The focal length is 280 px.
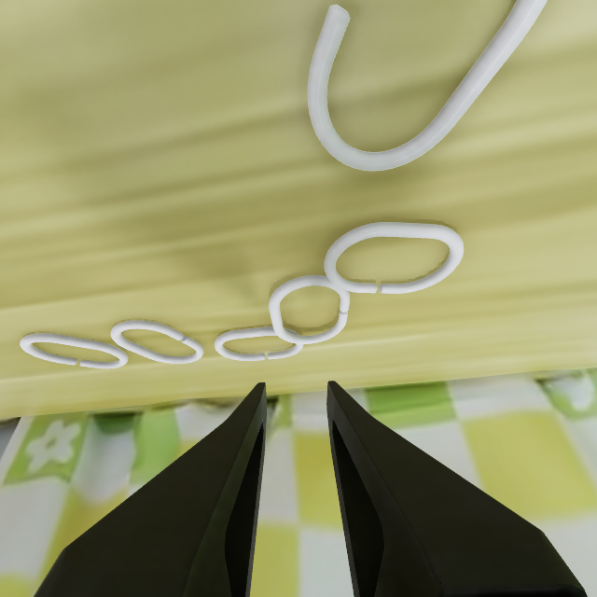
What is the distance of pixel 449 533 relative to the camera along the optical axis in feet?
0.131

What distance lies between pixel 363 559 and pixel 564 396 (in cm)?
25.2

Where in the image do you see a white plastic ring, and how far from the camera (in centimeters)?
(321, 282), 11.8 centimeters

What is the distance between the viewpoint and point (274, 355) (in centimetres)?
18.3

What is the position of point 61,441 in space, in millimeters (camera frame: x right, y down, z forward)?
(-243, 146, 283)

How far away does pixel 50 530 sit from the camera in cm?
24.7

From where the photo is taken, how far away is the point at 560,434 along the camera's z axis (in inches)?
8.49

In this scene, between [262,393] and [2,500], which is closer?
[262,393]

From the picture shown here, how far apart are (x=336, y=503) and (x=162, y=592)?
0.748 feet

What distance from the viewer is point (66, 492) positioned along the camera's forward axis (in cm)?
26.2

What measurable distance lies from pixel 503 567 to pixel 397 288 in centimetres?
10.0

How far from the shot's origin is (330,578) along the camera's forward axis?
0.194 m

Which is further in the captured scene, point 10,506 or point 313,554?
point 10,506

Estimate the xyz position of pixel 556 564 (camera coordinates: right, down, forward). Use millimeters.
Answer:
(34, 35, 36)

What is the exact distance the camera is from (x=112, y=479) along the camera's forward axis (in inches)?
10.68

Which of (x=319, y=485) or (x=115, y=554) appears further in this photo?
(x=319, y=485)

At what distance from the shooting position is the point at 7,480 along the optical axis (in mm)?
269

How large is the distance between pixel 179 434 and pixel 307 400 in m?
0.125
